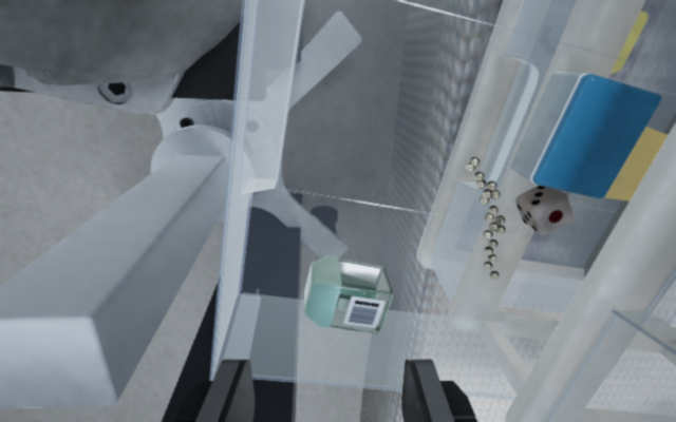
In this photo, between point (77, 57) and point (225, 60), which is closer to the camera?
point (77, 57)

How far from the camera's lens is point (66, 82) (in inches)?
4.20

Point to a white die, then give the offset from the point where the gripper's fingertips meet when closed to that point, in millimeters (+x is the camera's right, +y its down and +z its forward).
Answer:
(549, 212), offset (91, -51, 48)

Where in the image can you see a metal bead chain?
[493, 225]

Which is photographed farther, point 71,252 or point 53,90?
point 71,252

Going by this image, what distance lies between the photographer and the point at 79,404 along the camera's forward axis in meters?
0.243

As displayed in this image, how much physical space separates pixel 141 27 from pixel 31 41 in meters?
0.032

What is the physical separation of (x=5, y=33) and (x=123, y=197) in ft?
1.128

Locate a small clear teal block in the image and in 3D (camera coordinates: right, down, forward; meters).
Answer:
(362, 280), at (0.011, 0.030, 0.150)

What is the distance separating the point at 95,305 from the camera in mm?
226

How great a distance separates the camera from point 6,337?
0.215 metres

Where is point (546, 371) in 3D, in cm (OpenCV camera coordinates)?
(7.2, 5.6, 12.0)

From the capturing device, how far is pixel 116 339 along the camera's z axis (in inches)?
9.67

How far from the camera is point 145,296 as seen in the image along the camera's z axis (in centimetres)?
28.9

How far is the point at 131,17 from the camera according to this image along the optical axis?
0.347ft

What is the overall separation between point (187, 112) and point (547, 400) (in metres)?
0.717

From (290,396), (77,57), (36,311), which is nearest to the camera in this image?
(77,57)

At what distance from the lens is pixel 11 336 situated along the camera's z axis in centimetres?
21.5

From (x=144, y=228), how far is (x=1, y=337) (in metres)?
0.130

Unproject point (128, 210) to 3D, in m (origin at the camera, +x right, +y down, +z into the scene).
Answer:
(-0.219, -0.001, 0.361)
